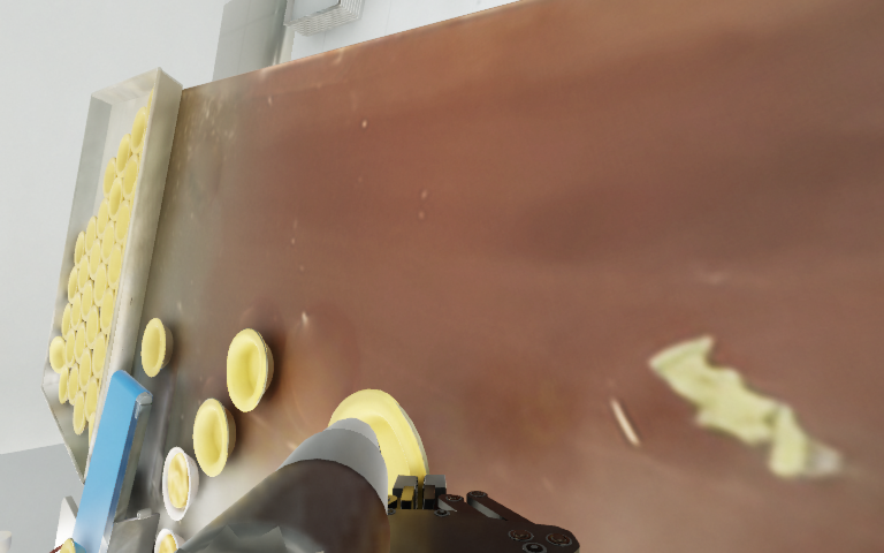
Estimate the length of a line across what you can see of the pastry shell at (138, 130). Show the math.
Actual size ≈ 7.7 cm
Opposite edges: (134, 154), (143, 106)
Apparent size = √((143 - 134)² + (154 - 106)²) = 49 px
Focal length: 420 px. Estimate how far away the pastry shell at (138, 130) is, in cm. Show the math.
Distance = focal length × actual size / apparent size = 420 × 7.7 / 49 = 66.0 cm
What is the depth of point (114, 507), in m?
0.487
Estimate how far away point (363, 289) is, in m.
0.323
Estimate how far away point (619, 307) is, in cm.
20.4
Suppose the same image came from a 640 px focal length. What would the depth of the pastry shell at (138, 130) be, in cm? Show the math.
Distance = focal length × actual size / apparent size = 640 × 7.7 / 49 = 100.6 cm
